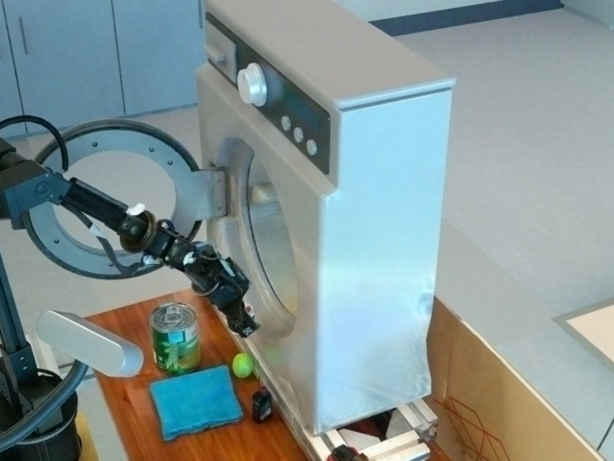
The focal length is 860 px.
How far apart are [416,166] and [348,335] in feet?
0.713

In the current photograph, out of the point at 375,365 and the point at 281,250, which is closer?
the point at 375,365

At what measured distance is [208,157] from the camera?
1.194 meters

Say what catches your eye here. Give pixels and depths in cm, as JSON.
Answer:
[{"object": "white washing machine dial", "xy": [256, 84], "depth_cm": 97.1}, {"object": "grey washing machine soap drawer", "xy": [217, 42], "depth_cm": 107.8}, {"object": "blue folded cloth", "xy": [213, 407], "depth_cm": 114.4}, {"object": "small black bottle", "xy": [263, 411], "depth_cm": 112.1}]

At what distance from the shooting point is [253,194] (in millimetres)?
1205

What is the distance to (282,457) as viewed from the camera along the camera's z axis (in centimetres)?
108.0

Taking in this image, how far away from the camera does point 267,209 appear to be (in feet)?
4.029

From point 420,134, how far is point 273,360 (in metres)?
0.407

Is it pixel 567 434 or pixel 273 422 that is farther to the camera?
pixel 273 422

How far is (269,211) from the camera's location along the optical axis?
1231 millimetres

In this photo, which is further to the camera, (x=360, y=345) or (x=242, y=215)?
(x=242, y=215)

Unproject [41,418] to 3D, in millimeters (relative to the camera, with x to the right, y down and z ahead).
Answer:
(-196, 138, 631)

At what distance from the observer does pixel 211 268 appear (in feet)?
3.359

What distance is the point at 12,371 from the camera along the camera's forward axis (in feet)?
2.972

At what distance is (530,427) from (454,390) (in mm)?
156

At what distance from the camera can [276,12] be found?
1042 mm

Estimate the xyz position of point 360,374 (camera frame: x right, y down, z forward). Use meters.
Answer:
(0.064, 0.173, 1.030)

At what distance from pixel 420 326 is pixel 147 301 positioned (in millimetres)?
502
